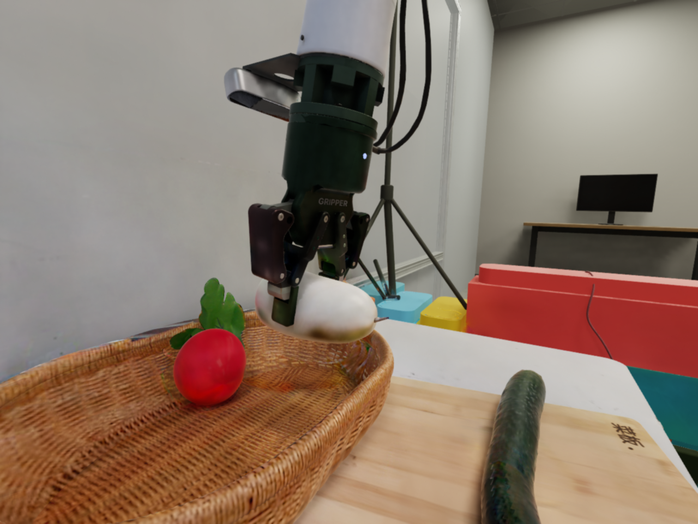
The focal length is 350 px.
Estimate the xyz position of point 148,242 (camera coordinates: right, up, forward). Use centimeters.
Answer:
(-37.7, 3.7, 65.7)

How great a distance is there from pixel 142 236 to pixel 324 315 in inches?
20.15

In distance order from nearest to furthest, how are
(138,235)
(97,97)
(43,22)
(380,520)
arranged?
(380,520) < (43,22) < (97,97) < (138,235)

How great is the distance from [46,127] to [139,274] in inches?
10.37

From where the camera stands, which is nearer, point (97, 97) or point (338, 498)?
point (338, 498)

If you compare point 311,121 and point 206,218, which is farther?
point 206,218

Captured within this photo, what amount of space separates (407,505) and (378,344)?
156 mm

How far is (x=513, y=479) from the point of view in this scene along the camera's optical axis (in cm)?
24.2

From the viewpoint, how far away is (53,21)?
1.656 feet

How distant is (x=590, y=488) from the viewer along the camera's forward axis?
0.280m

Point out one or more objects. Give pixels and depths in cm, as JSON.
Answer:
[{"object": "green cucumber", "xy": [516, 431], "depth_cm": 29.3}, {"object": "red radish", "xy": [206, 367], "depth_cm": 34.8}]

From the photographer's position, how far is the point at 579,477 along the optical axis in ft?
0.956

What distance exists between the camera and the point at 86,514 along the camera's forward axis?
234 millimetres

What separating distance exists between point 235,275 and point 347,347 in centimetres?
49.8

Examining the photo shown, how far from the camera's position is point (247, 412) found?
356 mm

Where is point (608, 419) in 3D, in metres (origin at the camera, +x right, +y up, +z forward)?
(0.279, -0.169, 0.378)

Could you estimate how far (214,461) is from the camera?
0.283 m

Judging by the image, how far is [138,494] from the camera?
0.824ft
